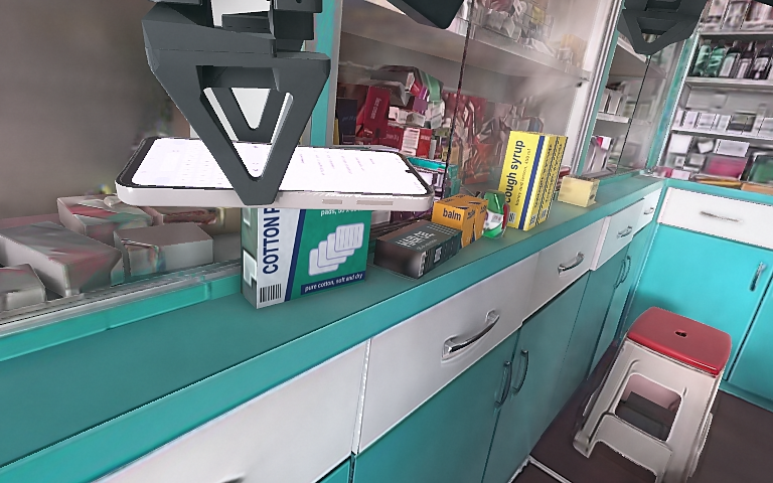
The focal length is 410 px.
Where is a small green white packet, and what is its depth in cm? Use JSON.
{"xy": [494, 215], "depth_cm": 67.4}
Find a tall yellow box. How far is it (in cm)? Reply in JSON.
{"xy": [533, 159], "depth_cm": 72.8}
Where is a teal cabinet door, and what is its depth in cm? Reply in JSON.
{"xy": [519, 430], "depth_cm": 115.6}
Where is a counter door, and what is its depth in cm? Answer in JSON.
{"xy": [609, 271], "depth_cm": 146.4}
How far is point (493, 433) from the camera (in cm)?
96.3
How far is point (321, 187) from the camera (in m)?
0.226
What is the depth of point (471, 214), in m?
0.623
